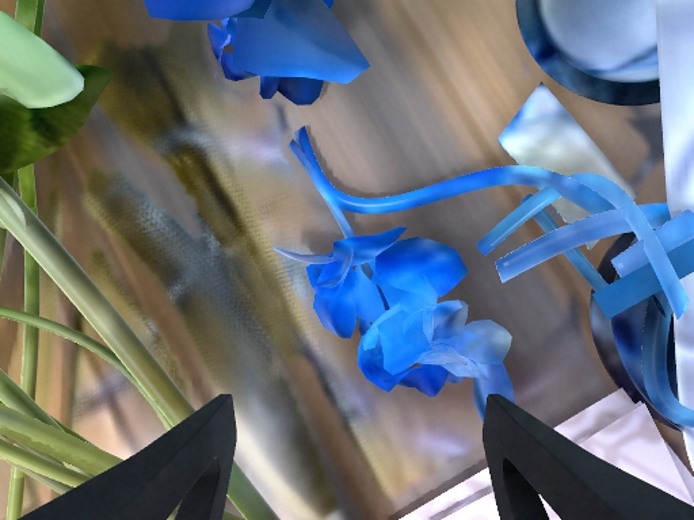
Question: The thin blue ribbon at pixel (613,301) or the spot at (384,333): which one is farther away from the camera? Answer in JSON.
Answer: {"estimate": "spot at (384,333)"}

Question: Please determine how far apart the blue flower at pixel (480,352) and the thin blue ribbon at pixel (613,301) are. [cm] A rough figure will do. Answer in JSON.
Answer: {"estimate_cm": 6}

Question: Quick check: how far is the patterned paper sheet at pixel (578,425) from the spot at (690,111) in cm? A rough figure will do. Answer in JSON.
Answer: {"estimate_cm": 11}

